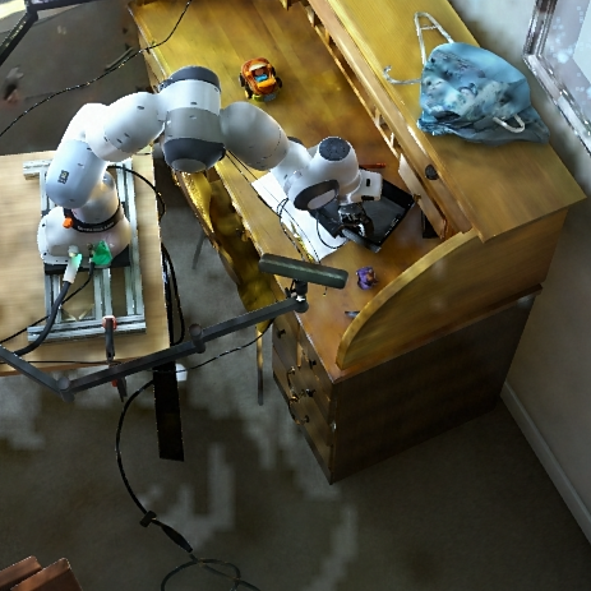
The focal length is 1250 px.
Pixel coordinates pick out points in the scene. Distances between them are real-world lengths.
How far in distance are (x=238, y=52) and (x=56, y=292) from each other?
85.5cm

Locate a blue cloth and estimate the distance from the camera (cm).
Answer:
[465,78], 264.7 cm

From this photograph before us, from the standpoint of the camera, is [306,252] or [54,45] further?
[54,45]

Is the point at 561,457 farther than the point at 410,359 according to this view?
Yes

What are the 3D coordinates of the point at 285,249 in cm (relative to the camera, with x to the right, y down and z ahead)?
(-2.5, -11.2, 305.2)

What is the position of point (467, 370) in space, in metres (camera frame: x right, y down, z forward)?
(0.454, 0.199, 3.297)

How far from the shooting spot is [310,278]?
7.933 feet

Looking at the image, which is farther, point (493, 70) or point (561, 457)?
point (561, 457)

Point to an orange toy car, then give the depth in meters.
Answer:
[262, 70], 3.243 meters

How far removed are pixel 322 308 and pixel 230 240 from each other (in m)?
0.501

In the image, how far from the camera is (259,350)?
3601 millimetres

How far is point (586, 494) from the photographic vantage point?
11.189 feet

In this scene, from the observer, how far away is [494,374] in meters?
3.423

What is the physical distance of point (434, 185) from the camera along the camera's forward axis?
8.877 feet

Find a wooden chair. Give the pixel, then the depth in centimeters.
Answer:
(201, 192), 343.3 centimeters

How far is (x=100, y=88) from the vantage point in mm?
3793

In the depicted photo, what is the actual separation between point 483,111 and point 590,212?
1.099 feet

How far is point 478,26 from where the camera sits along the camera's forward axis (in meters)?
2.882

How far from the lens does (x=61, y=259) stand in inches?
116.66

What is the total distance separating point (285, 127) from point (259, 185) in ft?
0.634
